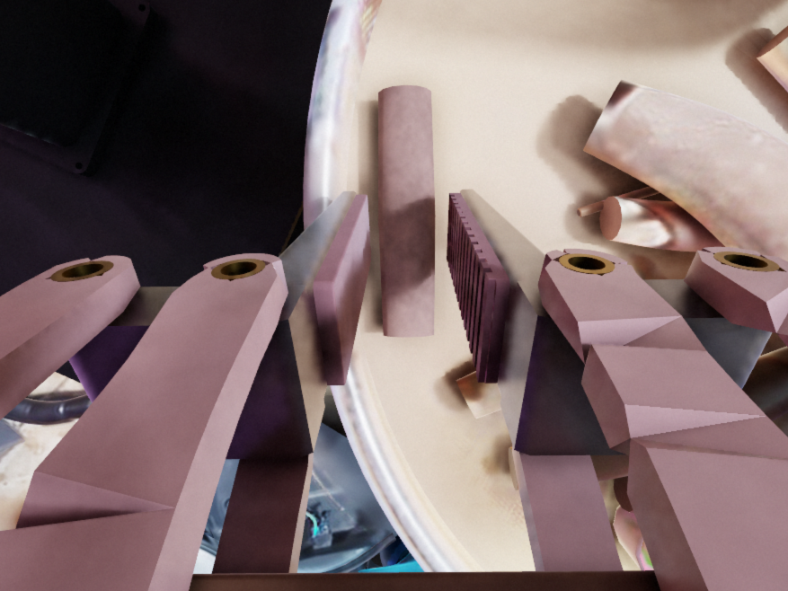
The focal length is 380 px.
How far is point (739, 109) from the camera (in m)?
0.122
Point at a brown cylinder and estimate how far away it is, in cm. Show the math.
Position in the image: (395, 174)
Endpoints: (407, 85), (407, 337)
Apparent span = 337 - 85 = 252 px
Real span: about 7.4 cm
Distance from the camera = focal length * real span / apparent span = 380 * 7.4 / 252 = 11.2 cm
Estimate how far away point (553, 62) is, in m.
0.121
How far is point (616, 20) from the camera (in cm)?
12.0
